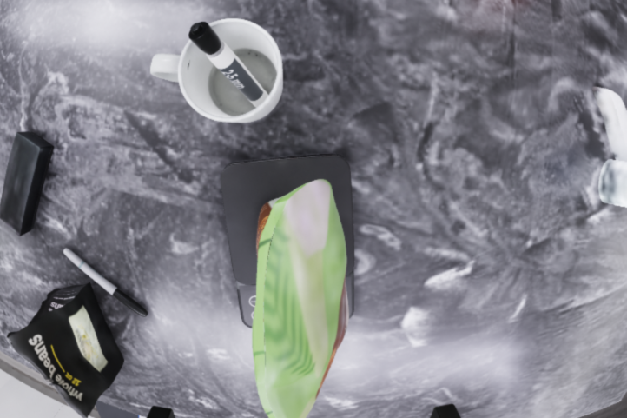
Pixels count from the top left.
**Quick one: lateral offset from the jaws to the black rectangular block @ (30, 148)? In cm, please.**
Left by 31.2 cm.

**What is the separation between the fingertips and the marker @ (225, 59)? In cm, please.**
23.7 cm.

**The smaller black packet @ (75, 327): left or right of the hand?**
Left.

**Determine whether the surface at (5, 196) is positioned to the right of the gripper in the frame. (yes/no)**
No.

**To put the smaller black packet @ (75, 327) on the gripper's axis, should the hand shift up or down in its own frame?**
Down.

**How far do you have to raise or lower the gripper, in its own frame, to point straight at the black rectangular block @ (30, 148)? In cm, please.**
Up by 7.9 cm.

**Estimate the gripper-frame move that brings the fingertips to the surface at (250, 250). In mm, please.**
Left by 47 mm, down by 30 mm, forward by 229 mm.

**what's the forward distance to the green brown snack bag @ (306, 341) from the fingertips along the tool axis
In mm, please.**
45 mm.

